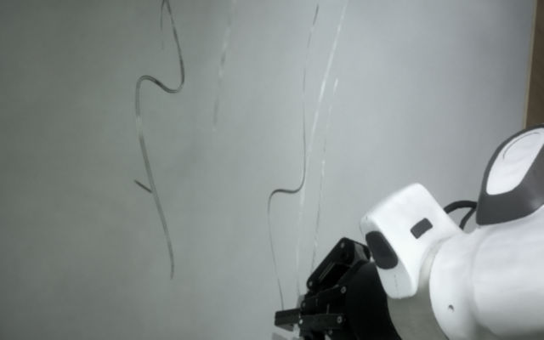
Query: I need to know which of the point at column 318, row 269 and the point at column 543, row 144 is farther from the camera.
[A] the point at column 543, row 144 [B] the point at column 318, row 269
Result: [B] the point at column 318, row 269
Query: I need to know which of the point at column 289, row 328 and the point at column 467, row 269 is farther from the camera.
[A] the point at column 467, row 269 [B] the point at column 289, row 328
Result: [B] the point at column 289, row 328
Query: Find the depth of the point at column 512, row 306.
[A] 200.2 cm [B] 123.3 cm [C] 75.9 cm [D] 325.0 cm
Result: [C] 75.9 cm
